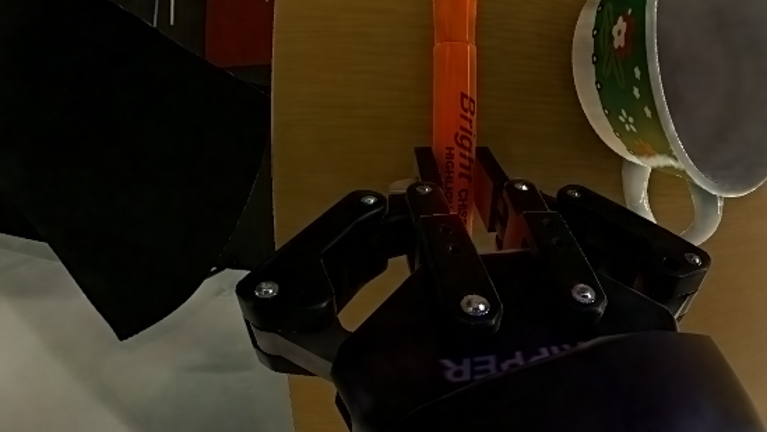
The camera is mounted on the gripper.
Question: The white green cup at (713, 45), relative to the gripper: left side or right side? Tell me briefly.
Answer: Looks like right.

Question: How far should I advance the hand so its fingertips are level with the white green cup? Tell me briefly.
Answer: The white green cup: 22 millimeters.

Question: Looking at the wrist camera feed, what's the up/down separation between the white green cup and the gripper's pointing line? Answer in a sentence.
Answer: Offset is 70 millimeters up.

